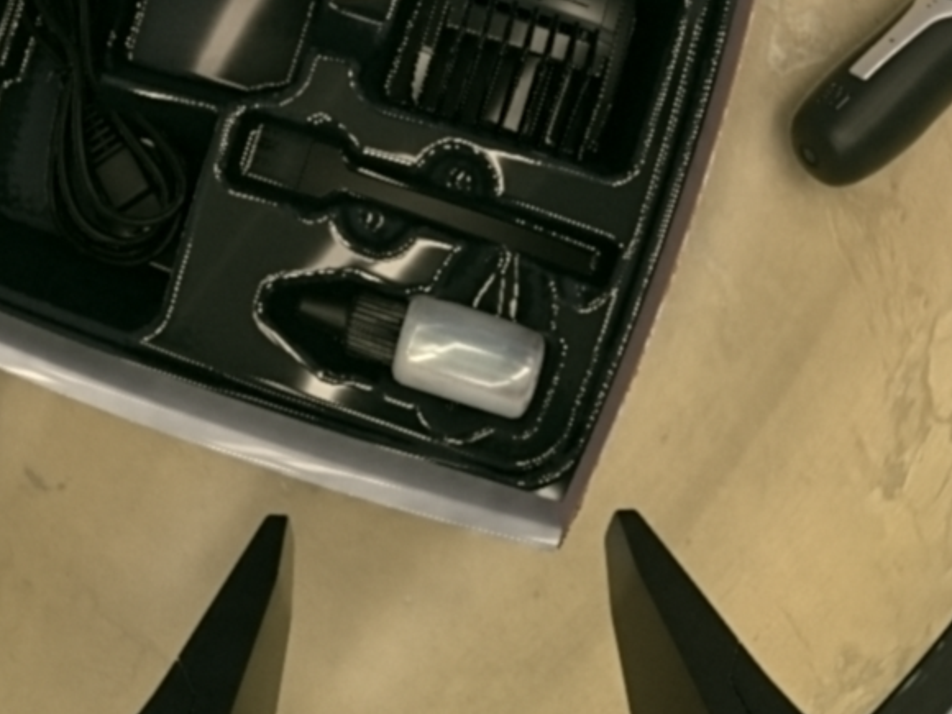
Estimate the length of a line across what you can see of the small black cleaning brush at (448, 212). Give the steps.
True size ≈ 6.8 cm
Endpoints: (303, 164), (592, 260)
Apparent size = √((592 − 303)² + (260 − 164)²) = 305 px
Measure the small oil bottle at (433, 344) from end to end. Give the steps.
True size ≈ 5.5 cm
Endpoints: (297, 302), (538, 377)
Apparent size = √((538 − 297)² + (377 − 302)²) = 252 px
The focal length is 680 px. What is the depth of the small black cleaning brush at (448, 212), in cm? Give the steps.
Distance = focal length × true size ÷ apparent size = 680 × 6.8 ÷ 305 = 15.2 cm
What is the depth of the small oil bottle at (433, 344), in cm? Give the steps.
Distance = focal length × true size ÷ apparent size = 680 × 5.5 ÷ 252 = 14.8 cm
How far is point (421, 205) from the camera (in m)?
0.146
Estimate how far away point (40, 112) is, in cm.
17.2
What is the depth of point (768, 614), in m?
0.222
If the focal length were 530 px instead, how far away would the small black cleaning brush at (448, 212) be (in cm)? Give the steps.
Distance = focal length × true size ÷ apparent size = 530 × 6.8 ÷ 305 = 11.8 cm
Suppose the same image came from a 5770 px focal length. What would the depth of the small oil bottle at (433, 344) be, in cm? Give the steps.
Distance = focal length × true size ÷ apparent size = 5770 × 5.5 ÷ 252 = 125.9 cm
